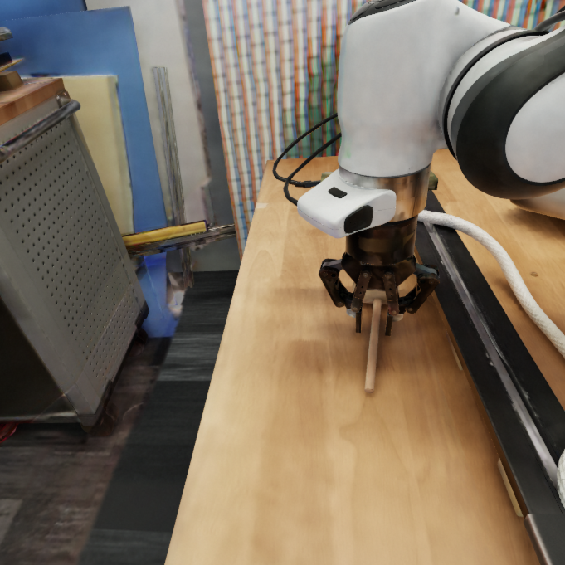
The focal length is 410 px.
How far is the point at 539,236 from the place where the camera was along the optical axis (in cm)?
70.2

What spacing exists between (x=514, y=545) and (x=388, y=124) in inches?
14.33

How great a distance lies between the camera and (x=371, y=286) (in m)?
0.493

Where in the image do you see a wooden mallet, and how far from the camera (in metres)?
[369,386], 0.468 metres

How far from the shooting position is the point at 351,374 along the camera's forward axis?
1.631 ft

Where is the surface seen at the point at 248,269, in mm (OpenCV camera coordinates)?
(-57, -22, 691)

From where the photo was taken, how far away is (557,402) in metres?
0.384

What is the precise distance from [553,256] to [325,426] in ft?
1.541

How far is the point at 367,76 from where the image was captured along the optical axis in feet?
1.101

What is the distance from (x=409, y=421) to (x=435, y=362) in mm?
94

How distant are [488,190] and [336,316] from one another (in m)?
0.303

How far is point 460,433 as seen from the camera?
16.76 inches

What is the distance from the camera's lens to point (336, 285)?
20.04 inches

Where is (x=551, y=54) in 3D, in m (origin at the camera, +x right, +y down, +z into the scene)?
(0.159, -0.135, 0.255)

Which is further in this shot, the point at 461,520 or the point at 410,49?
the point at 461,520

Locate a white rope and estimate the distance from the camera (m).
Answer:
[562,342], 0.494 m

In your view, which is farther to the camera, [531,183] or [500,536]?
[500,536]

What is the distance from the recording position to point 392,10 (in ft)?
1.020

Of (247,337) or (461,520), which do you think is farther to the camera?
(247,337)
